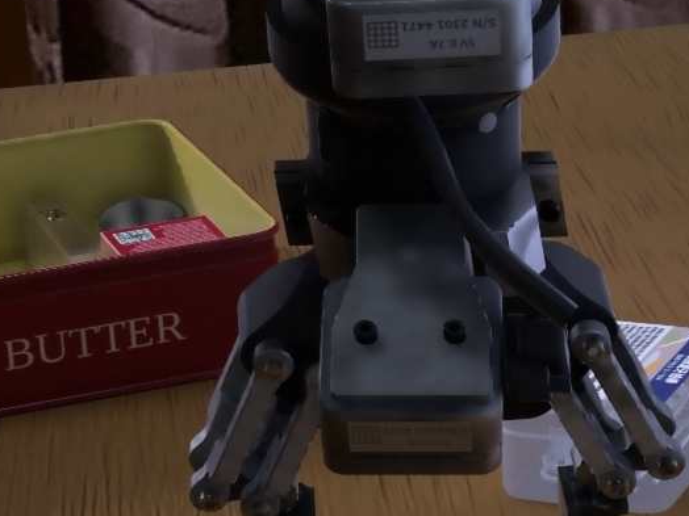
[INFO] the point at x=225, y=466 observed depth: 751 millimetres
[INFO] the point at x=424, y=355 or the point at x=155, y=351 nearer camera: the point at x=424, y=355
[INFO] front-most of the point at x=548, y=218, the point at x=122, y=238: the point at x=548, y=218
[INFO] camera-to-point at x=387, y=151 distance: 704 millimetres
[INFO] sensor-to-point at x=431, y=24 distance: 615 millimetres
